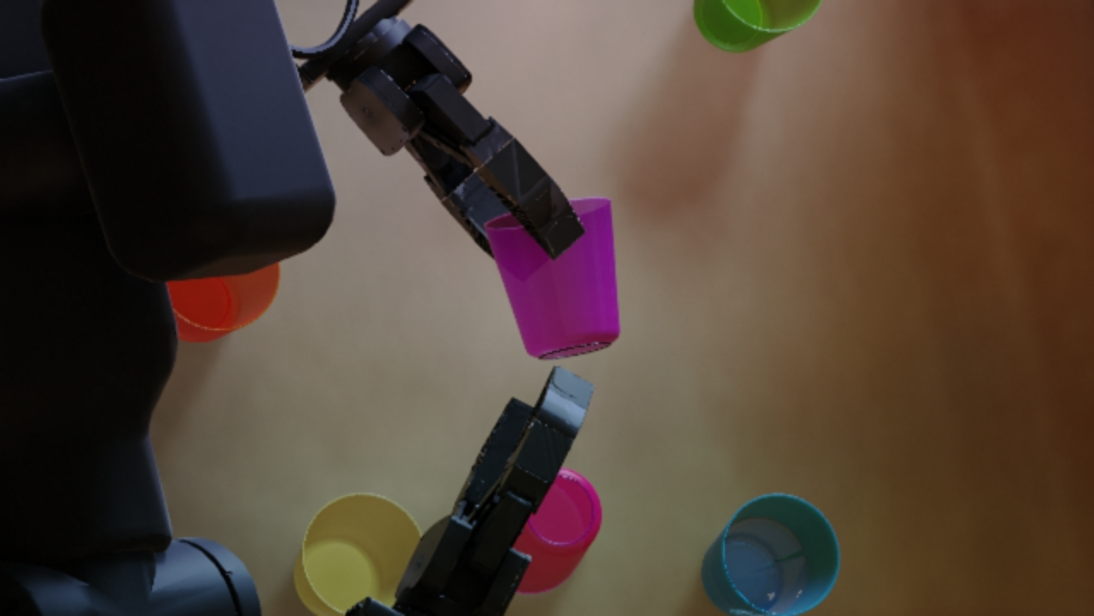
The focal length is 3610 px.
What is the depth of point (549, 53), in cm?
240.6
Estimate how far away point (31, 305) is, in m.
1.658
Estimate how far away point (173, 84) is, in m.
1.596
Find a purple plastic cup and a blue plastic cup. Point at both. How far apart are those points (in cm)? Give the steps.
Purple plastic cup: pixel (583, 307), depth ≈ 212.2 cm
Blue plastic cup: pixel (737, 575), depth ≈ 231.2 cm
Gap across the image ≈ 19.9 cm
Depth gap = 231.2 − 212.2 = 19.0 cm
Total distance = √(gap across the image² + depth gap²) = √(19.9² + 19.0²) = 27.5 cm
